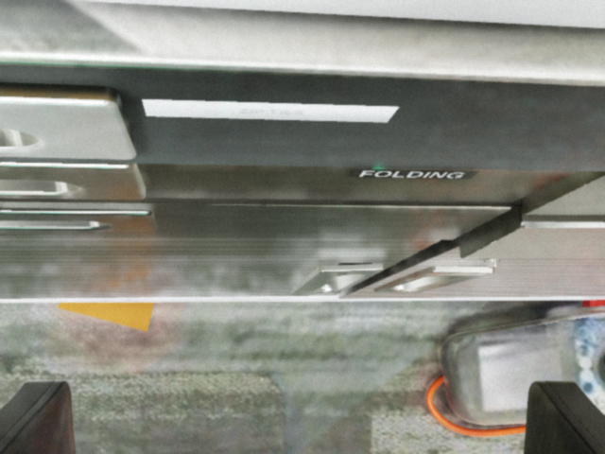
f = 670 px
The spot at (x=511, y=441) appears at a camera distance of 101.8 cm.
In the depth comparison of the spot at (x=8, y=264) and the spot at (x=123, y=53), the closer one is the spot at (x=123, y=53).
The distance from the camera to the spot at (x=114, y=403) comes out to 95.4 cm.
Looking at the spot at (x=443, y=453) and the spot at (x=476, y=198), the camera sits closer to the spot at (x=476, y=198).
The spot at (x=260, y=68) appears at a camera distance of 15.6 cm.
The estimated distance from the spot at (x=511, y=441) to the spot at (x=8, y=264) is 79.4 cm.
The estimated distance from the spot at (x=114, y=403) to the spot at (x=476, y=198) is 75.8 cm.
